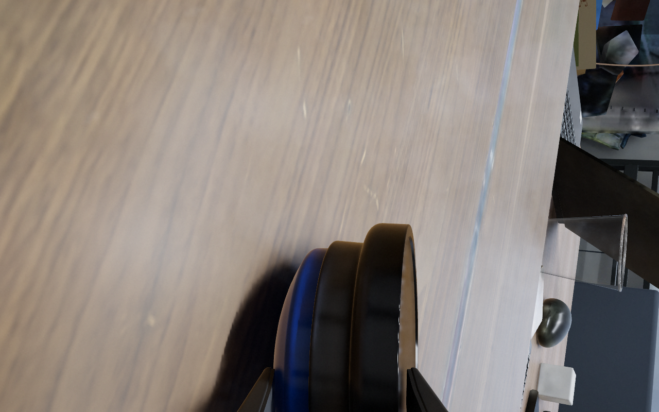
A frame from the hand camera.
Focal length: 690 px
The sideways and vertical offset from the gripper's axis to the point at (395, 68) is 25 mm to the right and 91 mm up.
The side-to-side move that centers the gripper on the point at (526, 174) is 169 mm to the right.
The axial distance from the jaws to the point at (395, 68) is 124 mm.
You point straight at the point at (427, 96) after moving 45 mm to the right and 78 mm up.
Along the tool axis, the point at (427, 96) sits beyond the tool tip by 164 mm.
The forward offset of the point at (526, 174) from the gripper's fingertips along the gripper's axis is 411 mm.
